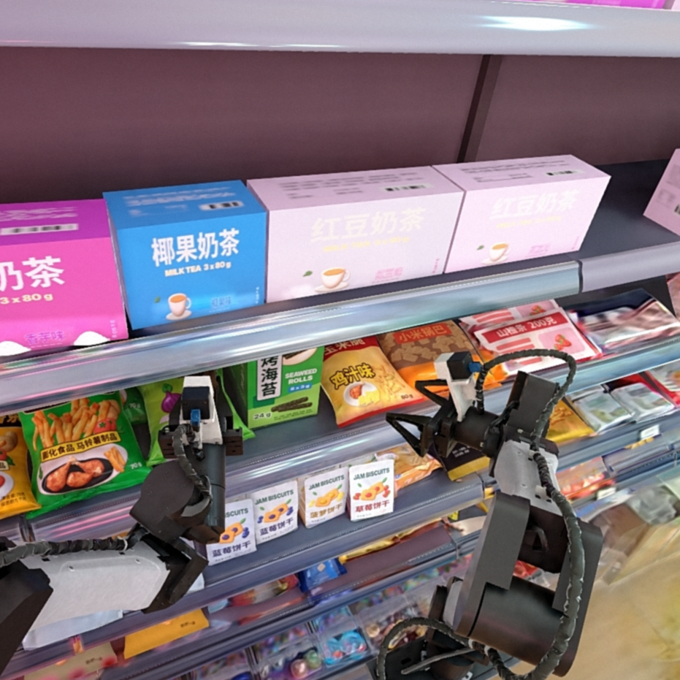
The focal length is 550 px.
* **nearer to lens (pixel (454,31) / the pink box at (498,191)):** pixel (454,31)
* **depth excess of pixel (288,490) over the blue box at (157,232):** 474 millimeters
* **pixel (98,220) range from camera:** 593 millimeters
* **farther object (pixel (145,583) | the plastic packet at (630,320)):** the plastic packet at (630,320)
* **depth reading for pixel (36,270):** 564 millimeters
